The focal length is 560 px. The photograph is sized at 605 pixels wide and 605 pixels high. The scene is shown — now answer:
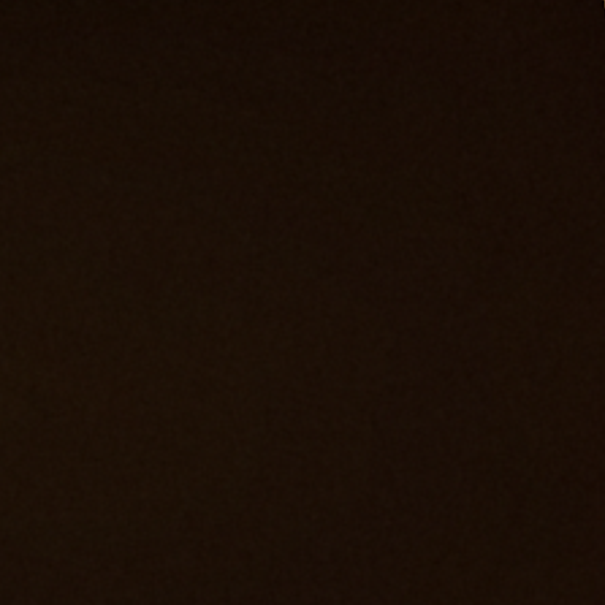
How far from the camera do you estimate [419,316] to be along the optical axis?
0.127 metres

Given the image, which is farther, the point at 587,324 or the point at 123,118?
the point at 587,324

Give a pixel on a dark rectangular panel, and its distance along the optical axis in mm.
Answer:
[69,261], 105 mm

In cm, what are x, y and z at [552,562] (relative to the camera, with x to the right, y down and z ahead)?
(7.5, 7.3, 14.0)

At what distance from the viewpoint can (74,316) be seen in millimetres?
105

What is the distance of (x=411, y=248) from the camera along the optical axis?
126 mm

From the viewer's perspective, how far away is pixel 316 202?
0.393ft

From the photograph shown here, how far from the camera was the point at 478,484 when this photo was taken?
0.132m

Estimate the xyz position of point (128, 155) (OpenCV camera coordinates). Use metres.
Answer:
(-0.035, -0.031, 0.109)

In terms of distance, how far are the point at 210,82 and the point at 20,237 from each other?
0.050 metres

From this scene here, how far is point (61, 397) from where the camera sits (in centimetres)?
10.4

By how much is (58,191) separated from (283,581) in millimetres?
99

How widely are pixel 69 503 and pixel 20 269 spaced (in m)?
0.049

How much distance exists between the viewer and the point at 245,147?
0.380 ft

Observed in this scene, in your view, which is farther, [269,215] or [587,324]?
[587,324]

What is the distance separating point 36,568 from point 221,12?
0.128 metres

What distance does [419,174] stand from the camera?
0.418 feet
